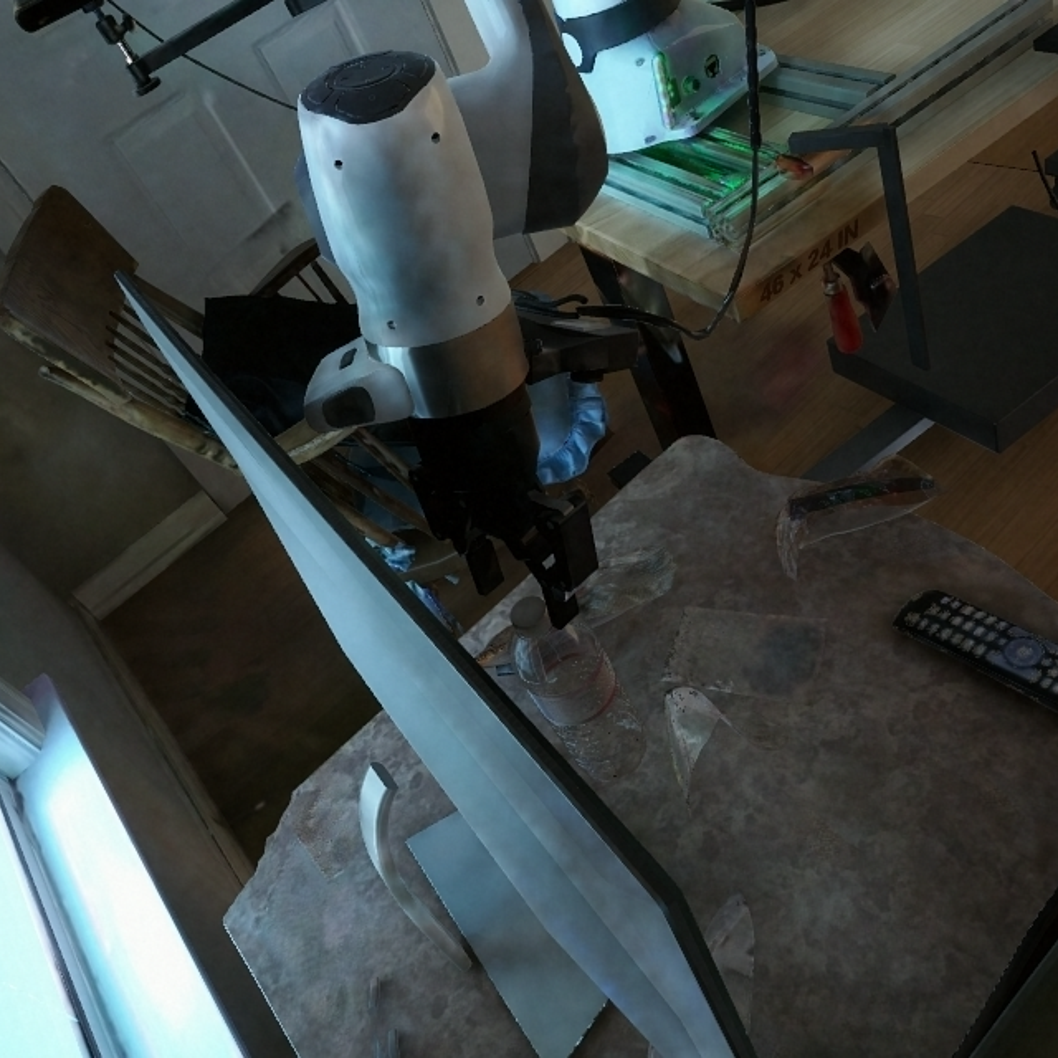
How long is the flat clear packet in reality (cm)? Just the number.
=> 13.1
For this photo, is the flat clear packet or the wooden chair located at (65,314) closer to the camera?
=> flat clear packet
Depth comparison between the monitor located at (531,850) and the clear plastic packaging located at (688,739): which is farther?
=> clear plastic packaging
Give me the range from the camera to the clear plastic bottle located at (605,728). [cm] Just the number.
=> 74.1
